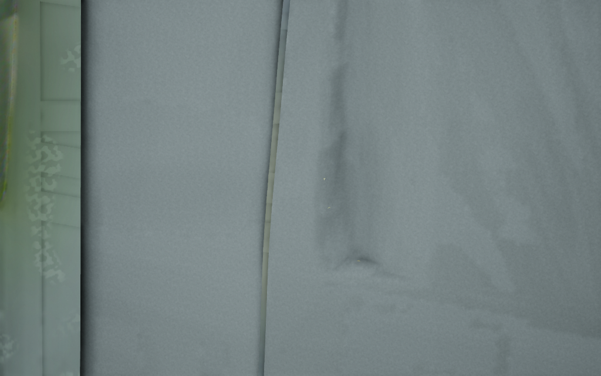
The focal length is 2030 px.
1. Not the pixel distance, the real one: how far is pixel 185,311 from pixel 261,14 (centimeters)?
Approximately 50 cm
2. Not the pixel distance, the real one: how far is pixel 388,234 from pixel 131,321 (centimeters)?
Approximately 46 cm
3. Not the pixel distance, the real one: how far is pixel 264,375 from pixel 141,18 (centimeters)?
Approximately 58 cm
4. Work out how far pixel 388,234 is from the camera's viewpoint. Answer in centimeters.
Approximately 300 cm
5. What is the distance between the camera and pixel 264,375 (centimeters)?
Approximately 313 cm
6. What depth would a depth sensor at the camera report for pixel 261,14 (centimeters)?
Approximately 294 cm
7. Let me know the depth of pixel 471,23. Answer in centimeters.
Approximately 285 cm
